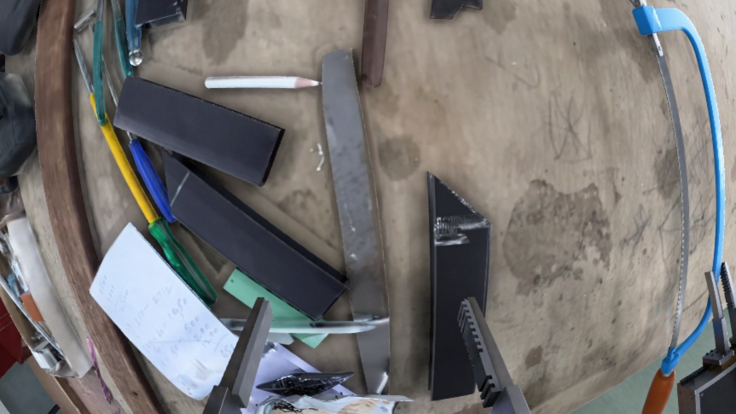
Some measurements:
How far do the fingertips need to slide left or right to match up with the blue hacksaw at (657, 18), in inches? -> Right by 8.7 in.
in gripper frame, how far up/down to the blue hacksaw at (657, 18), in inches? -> Up by 7.1 in.
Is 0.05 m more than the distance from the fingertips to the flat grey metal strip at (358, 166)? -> No.
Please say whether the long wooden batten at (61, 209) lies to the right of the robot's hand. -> No.
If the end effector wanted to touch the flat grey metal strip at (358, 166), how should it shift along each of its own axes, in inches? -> Left by 0.2 in, then up by 1.8 in, then forward by 3.2 in.
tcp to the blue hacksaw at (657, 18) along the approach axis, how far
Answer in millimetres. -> About 74 mm.
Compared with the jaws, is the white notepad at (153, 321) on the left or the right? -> Left.
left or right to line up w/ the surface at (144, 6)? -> Left.
